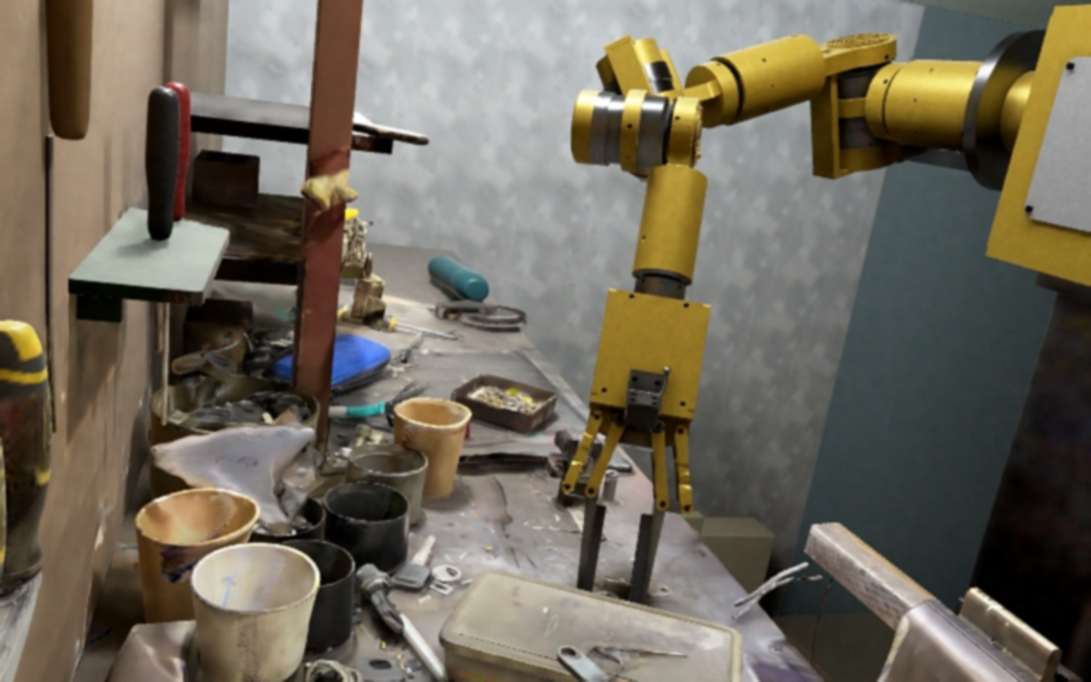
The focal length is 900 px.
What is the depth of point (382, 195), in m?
1.975
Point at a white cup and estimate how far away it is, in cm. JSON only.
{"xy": [272, 603], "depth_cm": 58.4}
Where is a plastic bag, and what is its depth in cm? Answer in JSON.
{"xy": [274, 453], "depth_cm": 63.8}
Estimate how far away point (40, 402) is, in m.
0.315
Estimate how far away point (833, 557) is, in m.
0.639
